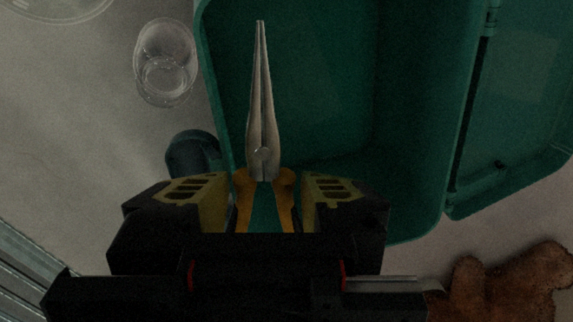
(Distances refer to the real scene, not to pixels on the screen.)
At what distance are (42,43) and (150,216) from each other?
23.5 centimetres

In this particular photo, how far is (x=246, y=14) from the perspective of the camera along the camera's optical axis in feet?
0.958

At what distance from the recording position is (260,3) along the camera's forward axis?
0.951 ft

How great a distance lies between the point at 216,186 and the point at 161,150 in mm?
207

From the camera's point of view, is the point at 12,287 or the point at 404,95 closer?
the point at 404,95

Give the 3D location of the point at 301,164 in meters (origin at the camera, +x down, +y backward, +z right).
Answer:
(0.004, -0.392, 0.016)

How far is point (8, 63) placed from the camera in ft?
0.903

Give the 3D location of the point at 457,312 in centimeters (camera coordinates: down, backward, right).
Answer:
(22.2, -55.7, 25.1)

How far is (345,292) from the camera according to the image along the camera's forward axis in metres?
0.099

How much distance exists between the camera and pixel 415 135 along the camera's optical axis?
303 mm

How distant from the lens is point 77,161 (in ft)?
1.100

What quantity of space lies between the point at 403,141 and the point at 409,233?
0.078 meters

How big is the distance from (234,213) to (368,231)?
0.096 m

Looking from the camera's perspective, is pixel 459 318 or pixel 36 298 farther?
pixel 459 318

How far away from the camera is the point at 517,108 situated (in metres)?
0.313

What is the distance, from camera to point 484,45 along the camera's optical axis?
8.73 inches

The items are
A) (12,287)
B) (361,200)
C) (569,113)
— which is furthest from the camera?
(12,287)
